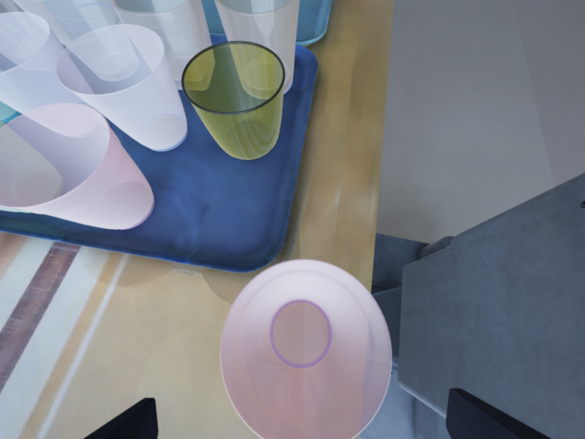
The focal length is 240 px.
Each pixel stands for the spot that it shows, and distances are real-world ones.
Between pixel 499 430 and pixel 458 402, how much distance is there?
0.55 inches

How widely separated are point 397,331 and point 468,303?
0.200 metres

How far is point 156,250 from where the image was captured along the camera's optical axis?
0.184 meters

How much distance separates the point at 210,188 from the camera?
0.704 ft

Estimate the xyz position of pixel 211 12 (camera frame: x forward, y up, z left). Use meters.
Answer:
(0.312, 0.271, 0.106)

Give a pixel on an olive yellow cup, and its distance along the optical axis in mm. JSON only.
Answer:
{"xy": [239, 119], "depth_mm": 162}

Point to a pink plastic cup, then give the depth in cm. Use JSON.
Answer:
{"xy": [284, 358], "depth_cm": 16.4}

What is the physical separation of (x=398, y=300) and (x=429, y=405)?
0.564 feet

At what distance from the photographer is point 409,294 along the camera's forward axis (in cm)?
32.7

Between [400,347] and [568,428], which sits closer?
[568,428]

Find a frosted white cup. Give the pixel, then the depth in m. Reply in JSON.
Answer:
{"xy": [121, 59], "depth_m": 0.198}

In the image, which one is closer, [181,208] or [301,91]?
[181,208]

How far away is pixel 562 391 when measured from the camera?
12.9 cm

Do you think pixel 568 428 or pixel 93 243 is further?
pixel 93 243

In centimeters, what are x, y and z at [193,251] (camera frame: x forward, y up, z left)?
(19.0, -2.5, 7.9)

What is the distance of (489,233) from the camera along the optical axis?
0.669ft

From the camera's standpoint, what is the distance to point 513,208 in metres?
0.186

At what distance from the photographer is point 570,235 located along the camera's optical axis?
0.461ft

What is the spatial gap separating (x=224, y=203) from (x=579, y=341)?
24.0cm

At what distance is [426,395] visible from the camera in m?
0.246
